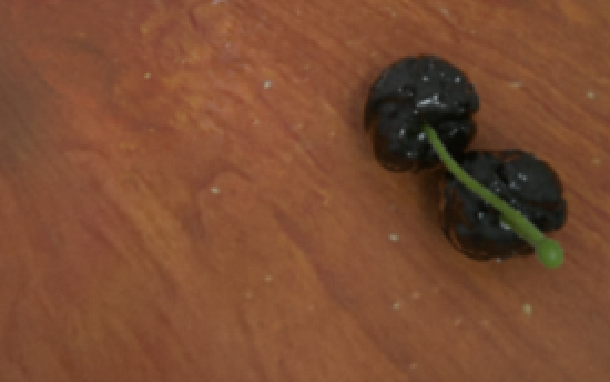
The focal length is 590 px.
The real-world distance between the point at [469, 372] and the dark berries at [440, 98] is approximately 6.5 centimeters.
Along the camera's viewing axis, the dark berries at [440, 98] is 14.2 centimeters out.
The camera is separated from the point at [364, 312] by 15.4 centimeters.
